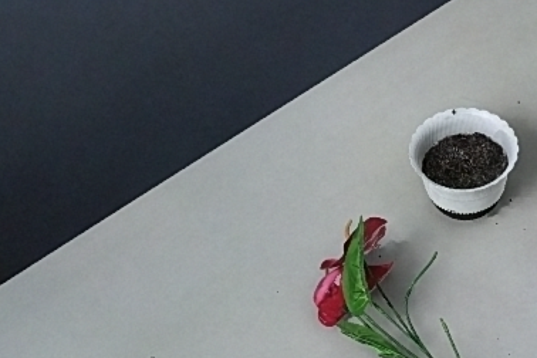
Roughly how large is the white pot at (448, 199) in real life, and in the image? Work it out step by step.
Actual size ≈ 12.1 cm
Edge pixels: (439, 207), (480, 110)
Size in pixels = √((480 - 439)² + (207 - 110)²) = 105 px
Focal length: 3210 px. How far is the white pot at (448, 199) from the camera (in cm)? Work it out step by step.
Depth = focal length · actual size / size in pixels = 3210 · 12.1 / 105 = 369.9 cm
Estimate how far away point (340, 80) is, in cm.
381.2
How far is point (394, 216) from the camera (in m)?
3.677
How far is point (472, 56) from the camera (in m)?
3.830
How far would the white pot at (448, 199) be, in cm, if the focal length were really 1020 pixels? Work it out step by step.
Depth = focal length · actual size / size in pixels = 1020 · 12.1 / 105 = 117.5 cm
